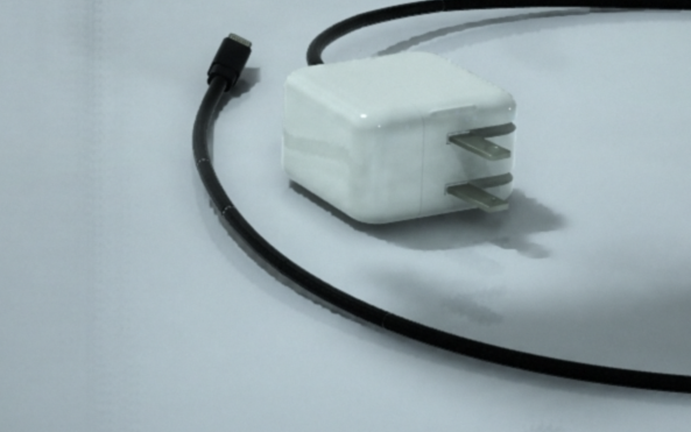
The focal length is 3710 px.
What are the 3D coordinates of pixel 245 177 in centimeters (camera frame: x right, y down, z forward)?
(-2.4, -0.9, 90.4)

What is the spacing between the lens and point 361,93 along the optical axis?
876 millimetres

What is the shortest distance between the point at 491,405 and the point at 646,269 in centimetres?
9.1

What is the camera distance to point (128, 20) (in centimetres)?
102.1

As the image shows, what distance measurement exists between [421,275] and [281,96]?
131mm

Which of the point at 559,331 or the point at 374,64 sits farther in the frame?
the point at 374,64

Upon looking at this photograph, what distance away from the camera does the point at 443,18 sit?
1032 millimetres

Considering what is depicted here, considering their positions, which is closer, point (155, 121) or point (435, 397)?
point (435, 397)

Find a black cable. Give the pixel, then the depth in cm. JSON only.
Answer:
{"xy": [237, 51], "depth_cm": 97.3}

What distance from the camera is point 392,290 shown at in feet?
2.74

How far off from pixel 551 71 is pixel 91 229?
17.3cm

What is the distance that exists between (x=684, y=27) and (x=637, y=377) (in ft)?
0.87

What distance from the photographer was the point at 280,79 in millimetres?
976

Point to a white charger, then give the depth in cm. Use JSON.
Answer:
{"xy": [442, 150], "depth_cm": 87.1}

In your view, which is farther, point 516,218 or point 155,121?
point 155,121

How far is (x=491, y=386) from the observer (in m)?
0.78

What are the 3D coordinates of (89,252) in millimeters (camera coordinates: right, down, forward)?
(-59, 8, 853)

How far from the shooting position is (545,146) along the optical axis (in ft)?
3.06

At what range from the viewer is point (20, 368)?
787 mm
